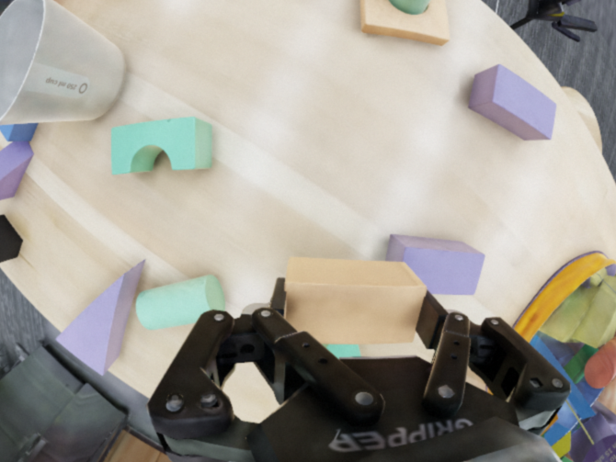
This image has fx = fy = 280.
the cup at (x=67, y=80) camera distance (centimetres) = 12
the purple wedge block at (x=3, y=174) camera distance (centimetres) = 18
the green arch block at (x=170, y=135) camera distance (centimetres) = 17
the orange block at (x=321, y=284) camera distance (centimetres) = 14
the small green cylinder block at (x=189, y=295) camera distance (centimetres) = 21
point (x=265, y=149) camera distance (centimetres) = 22
